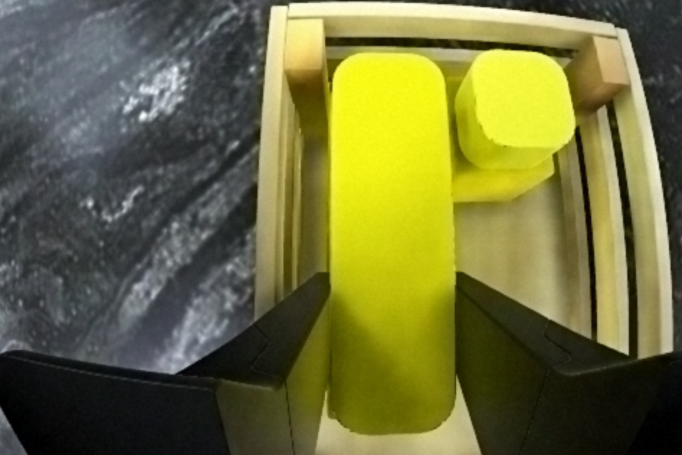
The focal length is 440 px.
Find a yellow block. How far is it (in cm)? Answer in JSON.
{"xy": [387, 225], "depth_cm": 9.9}
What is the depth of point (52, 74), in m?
0.172
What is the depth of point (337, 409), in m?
0.090
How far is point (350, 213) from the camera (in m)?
0.099
